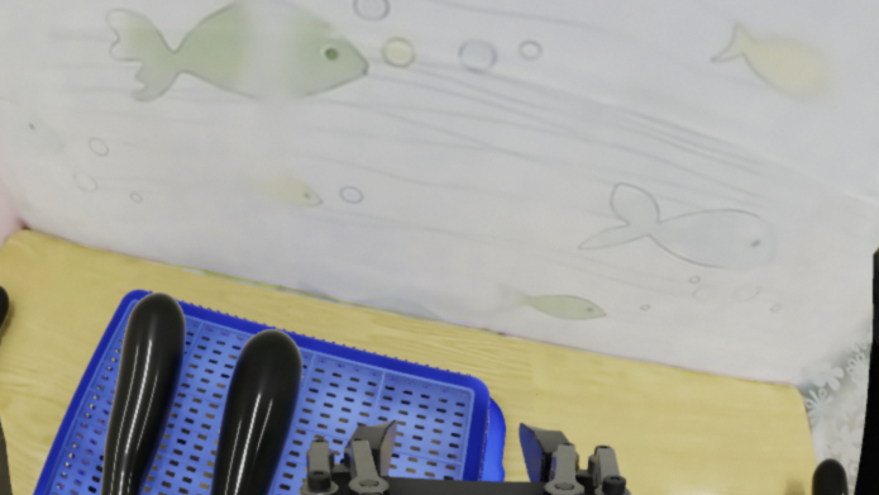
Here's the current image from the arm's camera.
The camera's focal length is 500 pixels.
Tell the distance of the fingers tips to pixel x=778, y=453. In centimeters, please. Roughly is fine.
About 45 cm.
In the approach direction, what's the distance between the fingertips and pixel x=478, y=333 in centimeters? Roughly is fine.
24 cm from the fingertips.
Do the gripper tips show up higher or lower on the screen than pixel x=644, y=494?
In the shot, the gripper tips appear higher than pixel x=644, y=494.
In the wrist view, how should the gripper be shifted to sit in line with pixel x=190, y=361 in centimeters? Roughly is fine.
Just 18 cm to the left and 2 cm up.
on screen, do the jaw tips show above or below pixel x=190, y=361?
The jaw tips appear below pixel x=190, y=361 in the camera image.
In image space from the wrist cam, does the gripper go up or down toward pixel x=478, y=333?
Go up to aim at pixel x=478, y=333.
